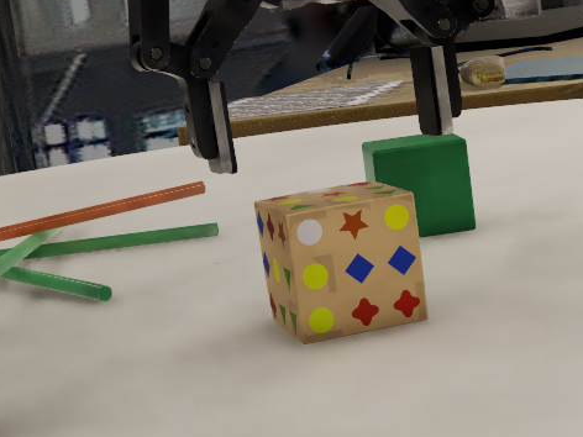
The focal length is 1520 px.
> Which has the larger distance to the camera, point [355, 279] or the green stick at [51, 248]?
the green stick at [51, 248]
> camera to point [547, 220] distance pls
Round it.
about 80 cm
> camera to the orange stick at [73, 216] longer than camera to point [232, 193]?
no
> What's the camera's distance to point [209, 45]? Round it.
about 59 cm
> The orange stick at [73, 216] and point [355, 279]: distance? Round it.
about 33 cm
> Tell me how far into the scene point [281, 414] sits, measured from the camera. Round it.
about 51 cm
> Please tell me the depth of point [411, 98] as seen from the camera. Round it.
about 161 cm
